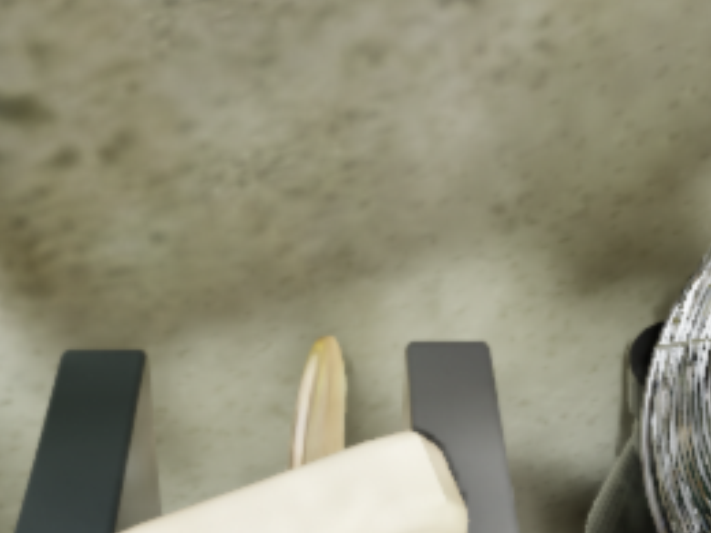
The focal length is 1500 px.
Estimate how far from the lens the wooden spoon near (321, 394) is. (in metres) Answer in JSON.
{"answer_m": 0.387}
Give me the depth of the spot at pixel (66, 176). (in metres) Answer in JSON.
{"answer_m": 0.345}
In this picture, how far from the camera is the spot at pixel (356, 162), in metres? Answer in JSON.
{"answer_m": 0.369}
